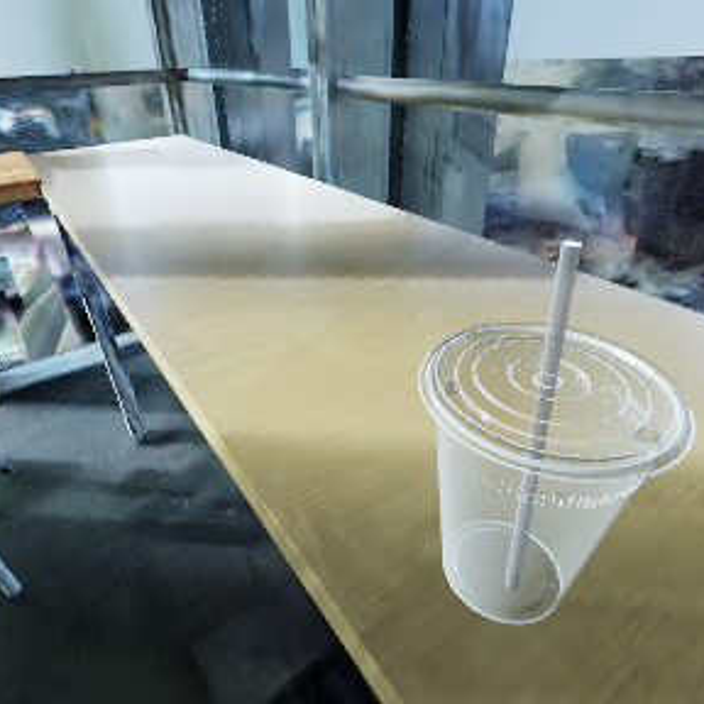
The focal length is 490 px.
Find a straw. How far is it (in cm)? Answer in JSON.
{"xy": [565, 297], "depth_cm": 17.8}
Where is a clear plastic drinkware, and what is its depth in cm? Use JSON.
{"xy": [473, 372], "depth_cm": 19.9}
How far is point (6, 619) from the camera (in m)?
1.003
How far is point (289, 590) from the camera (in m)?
1.032
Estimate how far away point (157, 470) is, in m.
1.341
